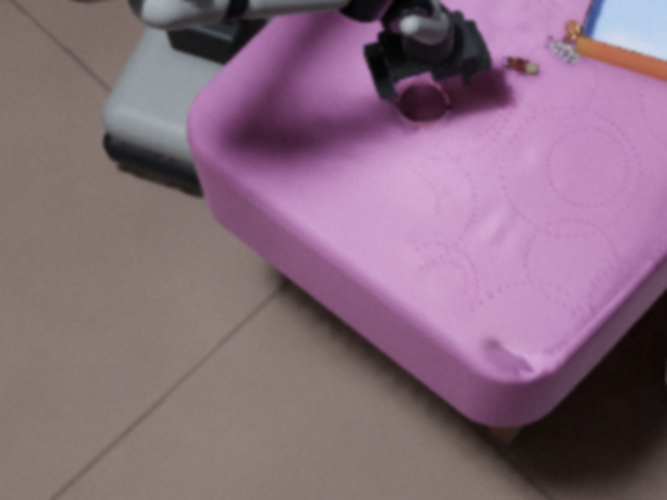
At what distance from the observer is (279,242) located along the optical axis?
60.99 inches

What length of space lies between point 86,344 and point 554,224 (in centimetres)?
90.7

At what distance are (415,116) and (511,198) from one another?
159 mm

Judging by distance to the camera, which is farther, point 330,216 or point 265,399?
point 265,399

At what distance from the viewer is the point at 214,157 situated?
1.501 metres

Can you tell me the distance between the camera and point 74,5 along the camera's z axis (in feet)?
7.539

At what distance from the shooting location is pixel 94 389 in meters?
2.003

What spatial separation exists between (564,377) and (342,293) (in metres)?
0.288

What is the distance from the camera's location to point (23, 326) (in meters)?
2.053

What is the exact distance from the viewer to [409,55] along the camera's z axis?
1.362 metres

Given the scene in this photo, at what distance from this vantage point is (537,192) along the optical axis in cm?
145.2

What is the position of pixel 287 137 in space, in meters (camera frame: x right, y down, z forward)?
(-0.056, -0.138, 1.503)

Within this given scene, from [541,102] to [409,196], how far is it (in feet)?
0.679

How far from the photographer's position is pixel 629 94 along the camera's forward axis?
4.907 feet

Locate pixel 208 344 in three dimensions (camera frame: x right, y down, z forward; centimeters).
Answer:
(-20.1, 15.2, 201.9)

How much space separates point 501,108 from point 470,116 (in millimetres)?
39

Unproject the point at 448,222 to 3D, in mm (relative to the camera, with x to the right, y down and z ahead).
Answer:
(135, -32, 1444)

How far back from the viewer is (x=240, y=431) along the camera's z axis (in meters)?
1.959

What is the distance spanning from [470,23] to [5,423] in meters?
1.035
